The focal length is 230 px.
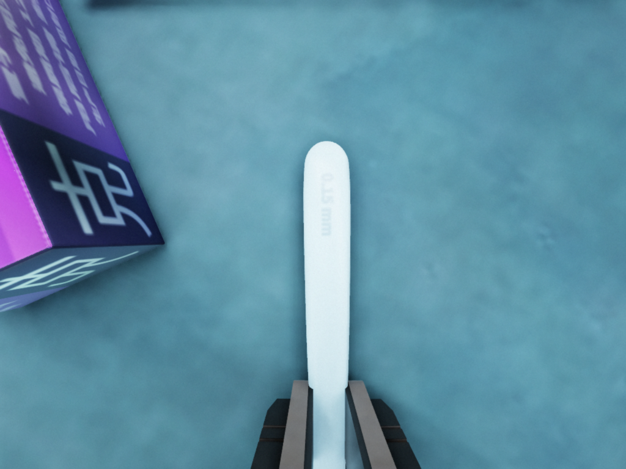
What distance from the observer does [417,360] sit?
8.6cm

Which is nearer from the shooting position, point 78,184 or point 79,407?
point 78,184

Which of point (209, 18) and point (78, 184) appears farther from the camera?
point (209, 18)

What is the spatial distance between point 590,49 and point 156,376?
0.687 ft

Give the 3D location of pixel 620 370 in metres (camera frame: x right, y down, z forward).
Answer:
(0.116, 0.051, 0.086)

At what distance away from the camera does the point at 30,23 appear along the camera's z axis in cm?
6.9

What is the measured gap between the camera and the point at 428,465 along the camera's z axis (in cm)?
8.5

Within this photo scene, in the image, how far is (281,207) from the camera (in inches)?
3.43

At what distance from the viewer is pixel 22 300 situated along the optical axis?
77 mm

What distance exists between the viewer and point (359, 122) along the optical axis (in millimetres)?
88

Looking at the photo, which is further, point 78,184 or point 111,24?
point 111,24

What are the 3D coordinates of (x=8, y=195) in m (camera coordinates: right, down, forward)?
(-0.065, -0.008, 0.049)

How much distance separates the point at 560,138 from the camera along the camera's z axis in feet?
0.29

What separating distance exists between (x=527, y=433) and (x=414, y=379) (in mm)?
47

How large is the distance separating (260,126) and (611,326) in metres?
0.15

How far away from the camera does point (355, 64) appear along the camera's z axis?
8.8cm

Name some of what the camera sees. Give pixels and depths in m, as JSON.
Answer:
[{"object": "light blue toothbrush", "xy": [322, 378], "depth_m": 0.070}]

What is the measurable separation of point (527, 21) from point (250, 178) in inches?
4.88
